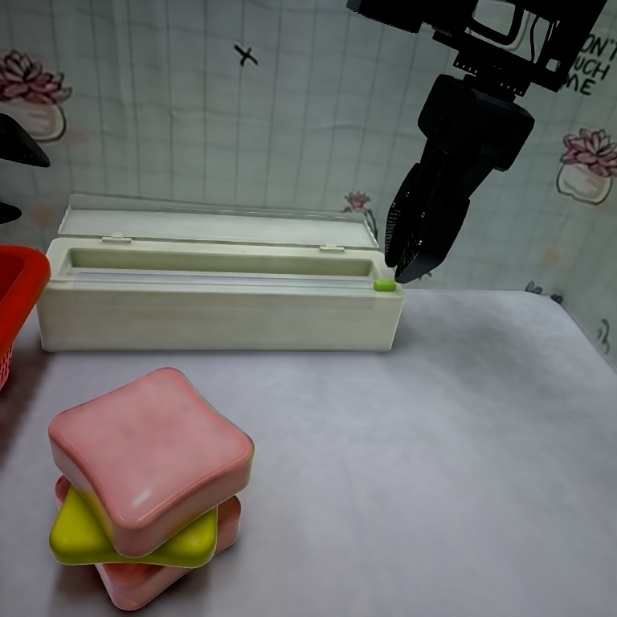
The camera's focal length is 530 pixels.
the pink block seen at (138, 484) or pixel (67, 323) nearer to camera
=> Pretty sure it's the pink block seen at (138, 484).
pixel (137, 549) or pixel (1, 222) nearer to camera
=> Pretty sure it's pixel (137, 549).
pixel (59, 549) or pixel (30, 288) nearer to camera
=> Pretty sure it's pixel (59, 549).
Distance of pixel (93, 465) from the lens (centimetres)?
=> It's 28.7 cm away.
